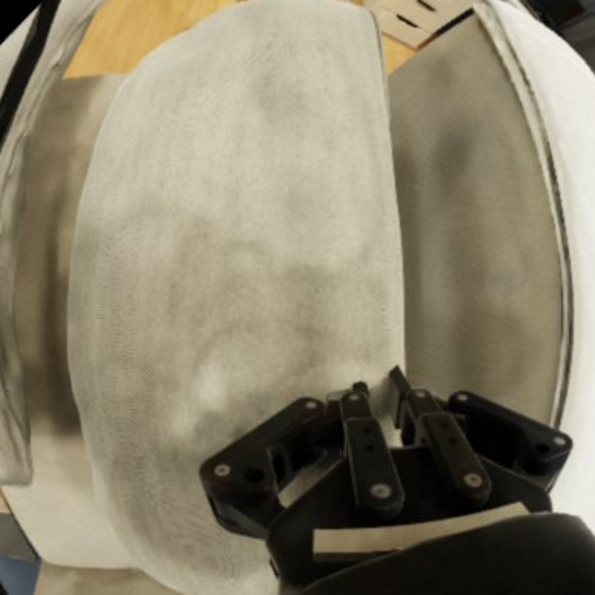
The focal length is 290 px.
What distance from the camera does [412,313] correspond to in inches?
18.09

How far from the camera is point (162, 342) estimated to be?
142 mm

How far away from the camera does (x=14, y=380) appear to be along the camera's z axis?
186mm

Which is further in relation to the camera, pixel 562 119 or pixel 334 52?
pixel 562 119

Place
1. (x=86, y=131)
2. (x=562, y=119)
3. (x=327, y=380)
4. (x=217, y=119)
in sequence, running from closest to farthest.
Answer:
1. (x=327, y=380)
2. (x=217, y=119)
3. (x=562, y=119)
4. (x=86, y=131)

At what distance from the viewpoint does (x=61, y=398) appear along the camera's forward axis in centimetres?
33.0

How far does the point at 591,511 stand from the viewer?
0.556 feet

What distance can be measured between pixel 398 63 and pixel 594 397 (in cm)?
177.9

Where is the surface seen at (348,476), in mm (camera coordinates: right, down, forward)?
(14, 52, 73)

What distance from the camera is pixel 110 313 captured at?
0.160m

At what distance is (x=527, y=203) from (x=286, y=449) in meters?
0.359

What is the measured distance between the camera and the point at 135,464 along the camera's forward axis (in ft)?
0.461

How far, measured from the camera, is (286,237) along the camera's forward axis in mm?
144

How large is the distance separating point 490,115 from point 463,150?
69 mm

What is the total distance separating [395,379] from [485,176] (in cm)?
32.8

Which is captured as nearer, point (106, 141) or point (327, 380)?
point (327, 380)

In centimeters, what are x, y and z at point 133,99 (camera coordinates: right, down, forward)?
(-14.2, -16.9, 18.3)

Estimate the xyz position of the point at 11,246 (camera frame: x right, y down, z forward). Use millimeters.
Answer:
(-309, -62, 205)

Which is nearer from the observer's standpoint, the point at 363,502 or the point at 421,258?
the point at 363,502

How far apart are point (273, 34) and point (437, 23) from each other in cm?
182.3

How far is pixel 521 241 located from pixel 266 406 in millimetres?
335

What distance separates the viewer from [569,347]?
0.214m

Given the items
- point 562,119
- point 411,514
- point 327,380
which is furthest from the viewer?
point 562,119
